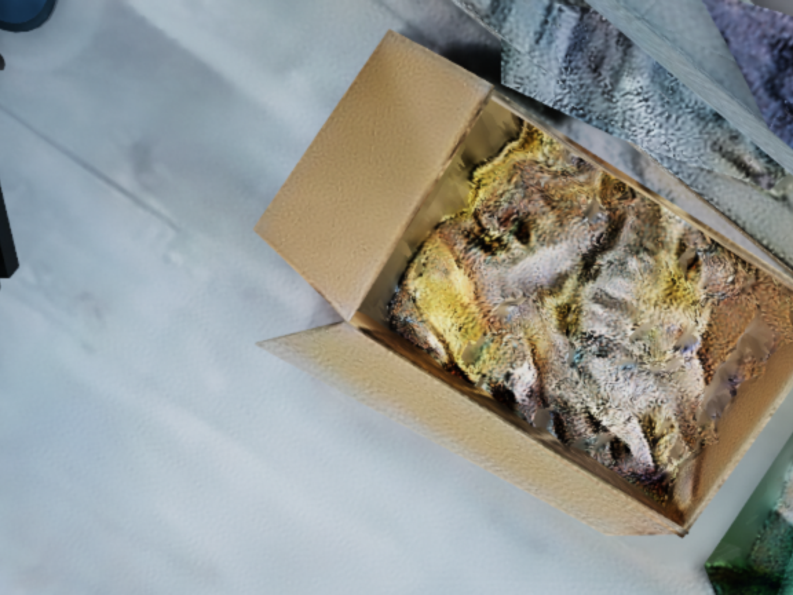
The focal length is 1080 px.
**Question:** Find the distance between the cardboard box and the camera. Answer in m.
**Answer:** 1.085 m

**Question:** is the cardboard box thinner than 0.6 m across
Return a boolean.
**Answer:** true

**Question:** real length of the cardboard box, in m?
**Answer:** 0.540 m

